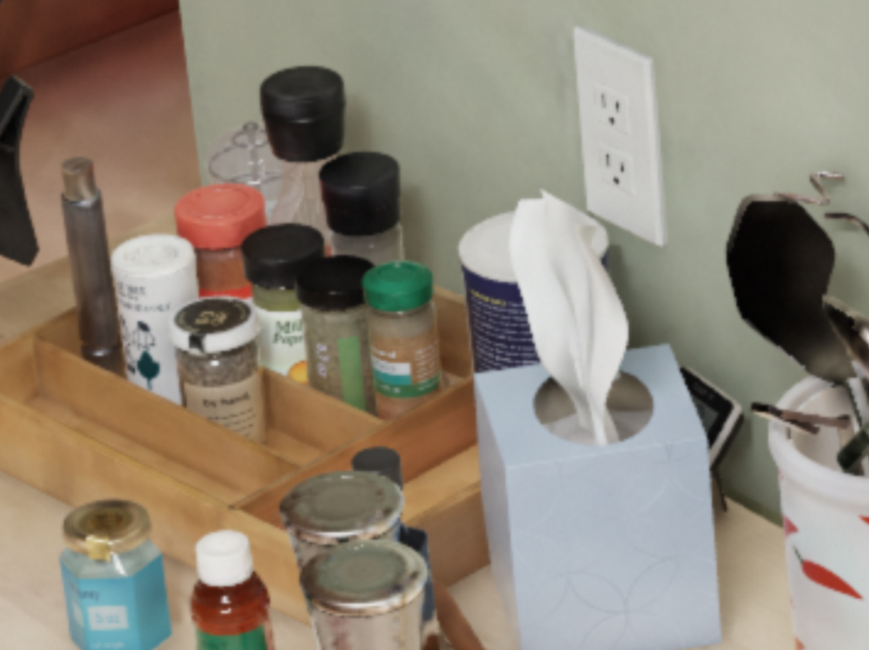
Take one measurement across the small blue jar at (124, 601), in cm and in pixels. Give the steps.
True size ≈ 5.7 cm
Endpoints: (66, 609), (166, 596)
Apparent size = √((166 - 66)² + (609 - 596)²) = 101 px
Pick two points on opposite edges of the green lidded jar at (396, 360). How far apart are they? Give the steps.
True size ≈ 4.1 cm
Endpoints: (370, 363), (439, 356)
Apparent size = √((439 - 370)² + (363 - 356)²) = 69 px
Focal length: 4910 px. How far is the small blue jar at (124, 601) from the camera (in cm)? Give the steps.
Depth = focal length · true size / apparent size = 4910 · 5.7 / 101 = 277.1 cm
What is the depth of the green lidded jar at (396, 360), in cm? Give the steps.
Depth = focal length · true size / apparent size = 4910 · 4.1 / 69 = 291.8 cm
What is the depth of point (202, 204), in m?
3.00
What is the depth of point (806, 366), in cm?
261.0
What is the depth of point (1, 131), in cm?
284.6
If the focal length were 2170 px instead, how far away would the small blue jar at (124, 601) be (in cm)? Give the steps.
Depth = focal length · true size / apparent size = 2170 · 5.7 / 101 = 122.5 cm
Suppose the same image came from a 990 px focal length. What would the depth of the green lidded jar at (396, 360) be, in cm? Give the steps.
Depth = focal length · true size / apparent size = 990 · 4.1 / 69 = 58.8 cm
